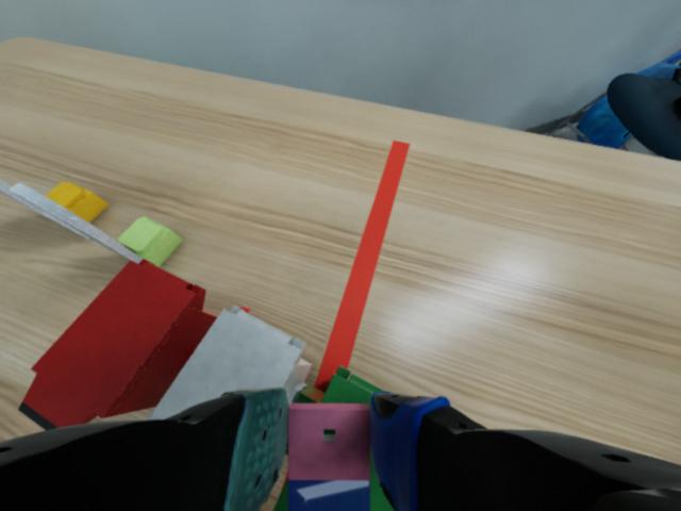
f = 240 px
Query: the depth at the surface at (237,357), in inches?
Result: 4.4
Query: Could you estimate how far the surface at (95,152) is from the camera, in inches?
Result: 10.9
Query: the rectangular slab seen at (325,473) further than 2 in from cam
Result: yes
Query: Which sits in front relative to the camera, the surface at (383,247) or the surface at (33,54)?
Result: surface at (383,247)
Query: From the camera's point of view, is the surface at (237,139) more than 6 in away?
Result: yes
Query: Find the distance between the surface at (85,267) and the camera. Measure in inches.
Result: 8.4
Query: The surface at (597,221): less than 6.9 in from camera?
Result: no
